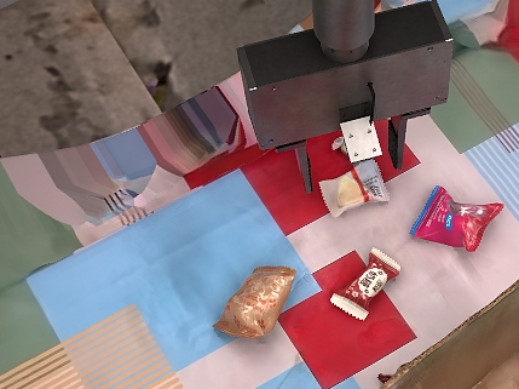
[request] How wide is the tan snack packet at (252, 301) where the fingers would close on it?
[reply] approximately 4.2 centimeters
